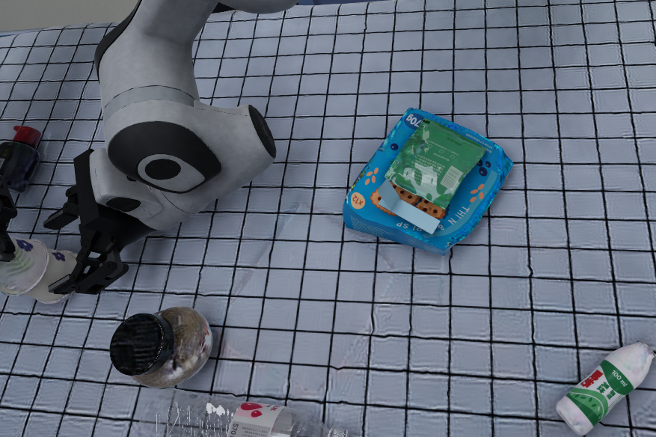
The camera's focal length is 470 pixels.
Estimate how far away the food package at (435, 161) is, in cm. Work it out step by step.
Real span ≈ 9.8 cm
Endpoints: (414, 194), (455, 131)
Apparent span = √((455 − 414)² + (194 − 131)²) = 75 px
Distance = focal length × real span / apparent span = 470 × 9.8 / 75 = 61.4 cm
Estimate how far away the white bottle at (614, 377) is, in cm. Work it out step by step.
Real span ≈ 11.9 cm
Endpoints: (566, 423), (648, 346)
Apparent span = √((648 − 566)² + (423 − 346)²) = 112 px
Distance = focal length × real span / apparent span = 470 × 11.9 / 112 = 49.9 cm
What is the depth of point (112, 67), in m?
0.473
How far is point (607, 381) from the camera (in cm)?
47.5
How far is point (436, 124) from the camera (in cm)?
59.7
